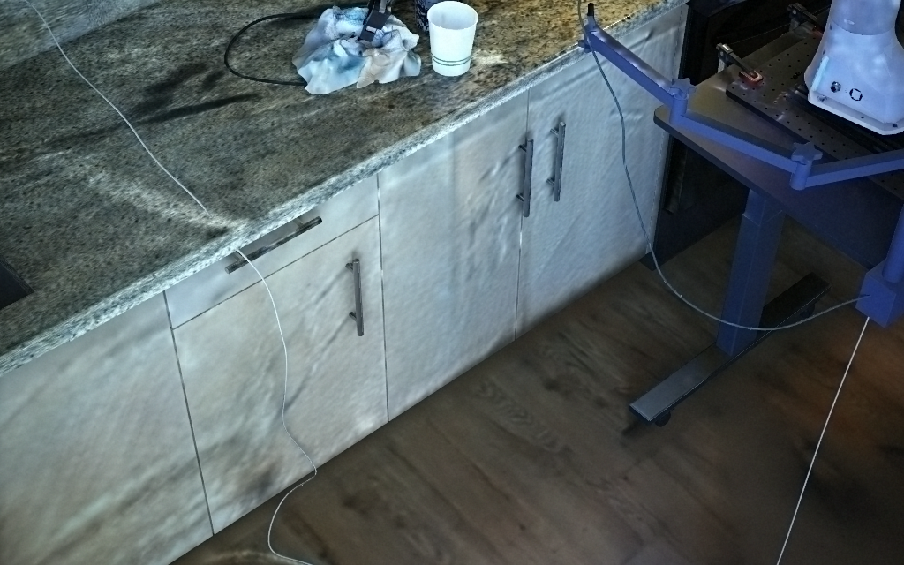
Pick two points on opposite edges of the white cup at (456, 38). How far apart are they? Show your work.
True size ≈ 7.7 cm
Opposite edges: (430, 38), (474, 38)
Size in the image = 474 − 430 = 44 px
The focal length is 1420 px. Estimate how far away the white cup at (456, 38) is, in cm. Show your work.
Depth = focal length × true size / size in the image = 1420 × 7.7 / 44 = 248.5 cm
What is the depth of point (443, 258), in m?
2.744
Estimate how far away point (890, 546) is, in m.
2.860
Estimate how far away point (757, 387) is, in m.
3.148
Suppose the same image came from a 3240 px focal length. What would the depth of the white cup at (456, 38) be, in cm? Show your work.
Depth = focal length × true size / size in the image = 3240 × 7.7 / 44 = 567.0 cm
